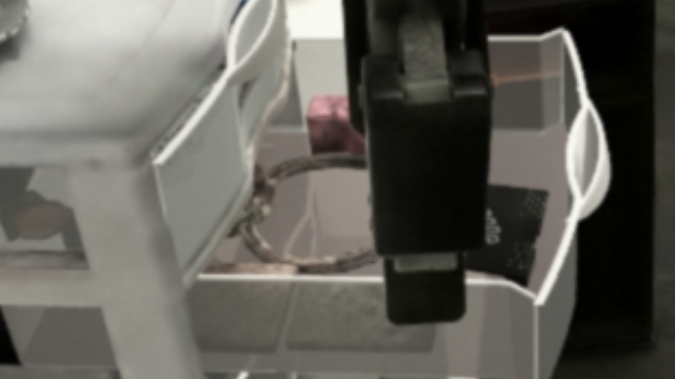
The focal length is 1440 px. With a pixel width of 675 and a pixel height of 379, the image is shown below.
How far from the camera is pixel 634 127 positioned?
5.196 ft

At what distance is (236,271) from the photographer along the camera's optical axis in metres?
0.541

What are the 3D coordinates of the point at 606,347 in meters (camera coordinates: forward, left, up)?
(1.765, -0.331, -0.195)

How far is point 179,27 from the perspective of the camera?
477 mm

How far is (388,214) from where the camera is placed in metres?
0.334

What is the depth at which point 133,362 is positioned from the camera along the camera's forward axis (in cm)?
48.6

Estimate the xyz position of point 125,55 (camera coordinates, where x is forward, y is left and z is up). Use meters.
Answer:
(0.471, 0.068, 0.043)

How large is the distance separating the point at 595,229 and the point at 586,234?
0.011m

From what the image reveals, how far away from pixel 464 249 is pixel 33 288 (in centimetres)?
18.0

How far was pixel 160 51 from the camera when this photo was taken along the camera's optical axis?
0.466 m

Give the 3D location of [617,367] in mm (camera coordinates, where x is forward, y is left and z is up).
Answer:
(1749, -342, -218)

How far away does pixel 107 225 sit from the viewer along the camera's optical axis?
0.451 m

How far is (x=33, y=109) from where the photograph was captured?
0.446 m

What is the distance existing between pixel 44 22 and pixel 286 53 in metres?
0.111

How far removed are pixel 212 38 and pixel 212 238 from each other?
0.219ft

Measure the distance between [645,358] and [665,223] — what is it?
267 millimetres

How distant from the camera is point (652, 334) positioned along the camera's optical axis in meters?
1.762
